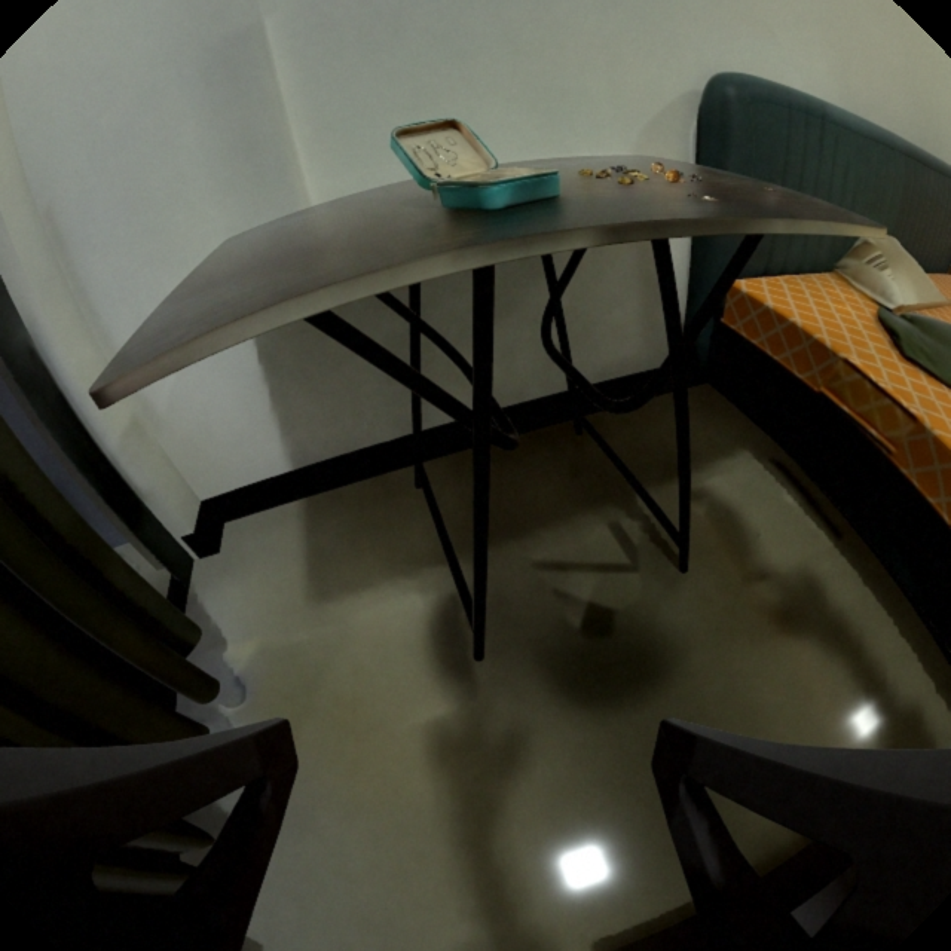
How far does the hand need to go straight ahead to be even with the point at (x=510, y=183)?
253 mm along the approach axis.
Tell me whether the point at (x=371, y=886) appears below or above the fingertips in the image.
In the image, the point at (x=371, y=886) is below the fingertips.
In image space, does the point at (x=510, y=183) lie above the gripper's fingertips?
Yes.
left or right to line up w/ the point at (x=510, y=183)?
Confirmed: right.
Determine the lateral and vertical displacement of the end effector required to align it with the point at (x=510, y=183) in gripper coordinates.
You'd move 30 mm right and 304 mm up.
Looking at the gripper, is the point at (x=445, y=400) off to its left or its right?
Left!
